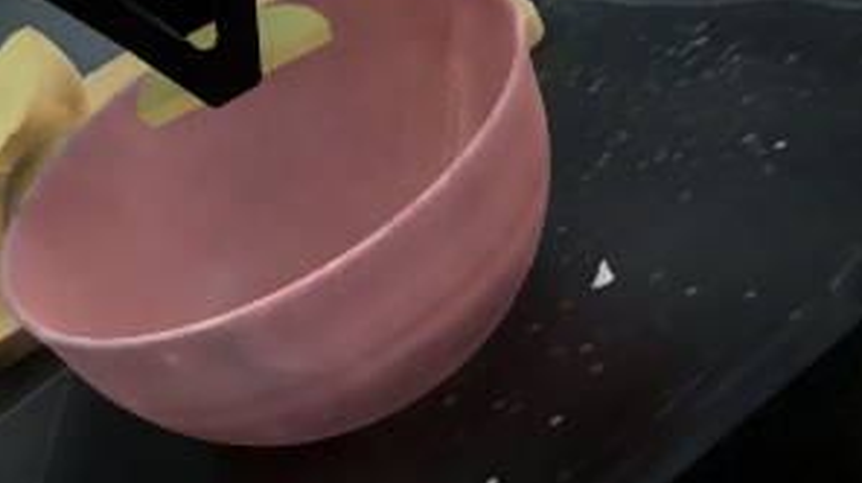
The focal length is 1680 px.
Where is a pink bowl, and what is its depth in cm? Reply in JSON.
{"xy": [368, 155], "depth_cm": 49.4}
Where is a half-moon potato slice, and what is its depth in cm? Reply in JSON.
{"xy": [304, 33], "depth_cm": 42.2}
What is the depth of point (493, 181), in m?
0.38
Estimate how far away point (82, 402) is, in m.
0.51
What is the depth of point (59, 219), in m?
0.47
